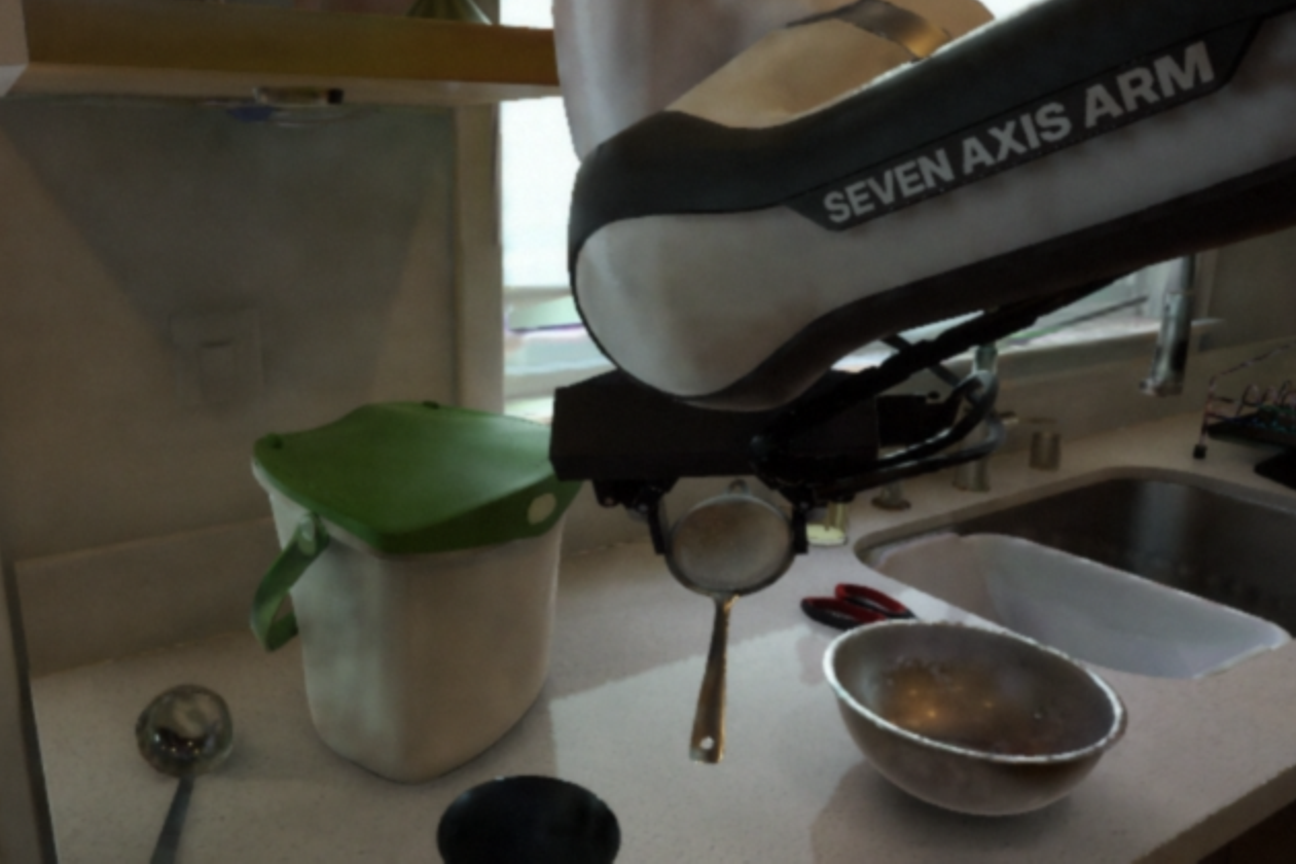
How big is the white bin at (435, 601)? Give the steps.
Real span ≈ 30.7 cm
Opposite edges: (365, 768), (429, 401)
Span in pixels = √((429 − 365)² + (768 − 401)²) = 373 px
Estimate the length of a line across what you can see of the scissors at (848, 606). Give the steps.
Real span ≈ 9.7 cm
Opposite edges: (804, 614), (894, 598)
Span in pixels = √((894 − 804)² + (614 − 598)²) = 91 px
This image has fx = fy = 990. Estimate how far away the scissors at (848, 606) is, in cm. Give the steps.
Depth = focal length × real span / span in pixels = 990 × 9.7 / 91 = 105.5 cm
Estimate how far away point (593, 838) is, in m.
0.449
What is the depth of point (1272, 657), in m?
0.901
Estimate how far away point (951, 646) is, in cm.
79.8
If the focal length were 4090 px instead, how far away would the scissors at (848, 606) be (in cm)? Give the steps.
Depth = focal length × real span / span in pixels = 4090 × 9.7 / 91 = 436.0 cm
